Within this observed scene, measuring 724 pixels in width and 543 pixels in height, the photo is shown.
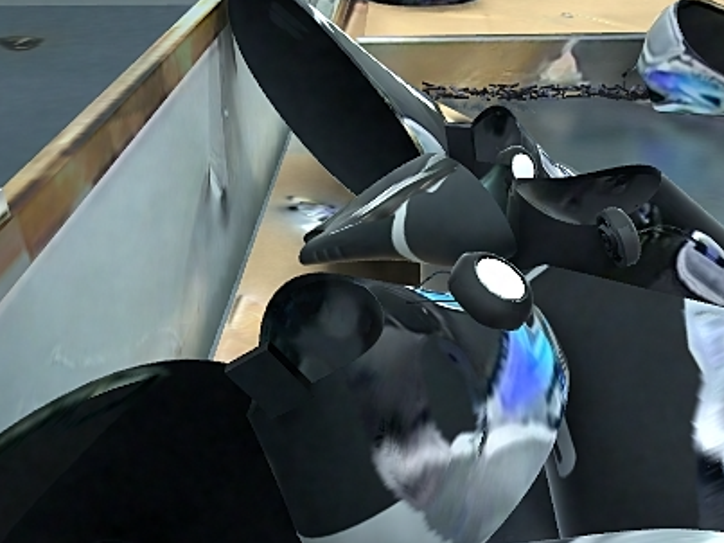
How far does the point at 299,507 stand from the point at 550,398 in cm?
11.0

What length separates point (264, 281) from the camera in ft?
1.96

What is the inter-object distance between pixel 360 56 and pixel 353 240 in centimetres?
20.9

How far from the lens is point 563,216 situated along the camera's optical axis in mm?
450

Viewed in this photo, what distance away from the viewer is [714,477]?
0.30 meters

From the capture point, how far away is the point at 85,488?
1.022ft

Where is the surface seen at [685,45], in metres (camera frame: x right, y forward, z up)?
(0.324, 0.834, 0.225)

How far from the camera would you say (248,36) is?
27.79 inches

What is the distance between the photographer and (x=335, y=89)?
739 millimetres

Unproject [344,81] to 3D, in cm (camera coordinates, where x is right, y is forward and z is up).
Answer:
(-1.5, 74.2, 16.6)

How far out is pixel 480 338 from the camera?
31.3 centimetres

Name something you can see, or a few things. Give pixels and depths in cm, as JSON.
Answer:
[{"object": "shoe", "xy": [293, 40], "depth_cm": 72.1}]

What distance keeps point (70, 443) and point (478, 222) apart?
23.2cm

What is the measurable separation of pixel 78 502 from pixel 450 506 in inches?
5.62

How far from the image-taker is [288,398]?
26.6 centimetres
